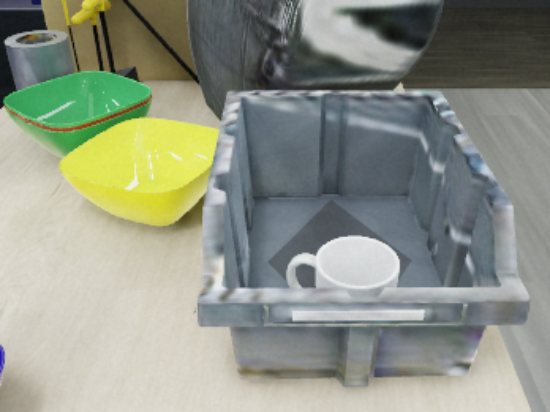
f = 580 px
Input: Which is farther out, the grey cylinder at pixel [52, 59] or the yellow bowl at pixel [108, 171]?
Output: the grey cylinder
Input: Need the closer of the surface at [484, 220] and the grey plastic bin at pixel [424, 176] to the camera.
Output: the surface at [484, 220]
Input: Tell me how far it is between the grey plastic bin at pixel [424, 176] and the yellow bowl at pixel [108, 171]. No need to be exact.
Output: roughly 45 cm
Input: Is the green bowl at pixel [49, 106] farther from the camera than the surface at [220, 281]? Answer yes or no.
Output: yes
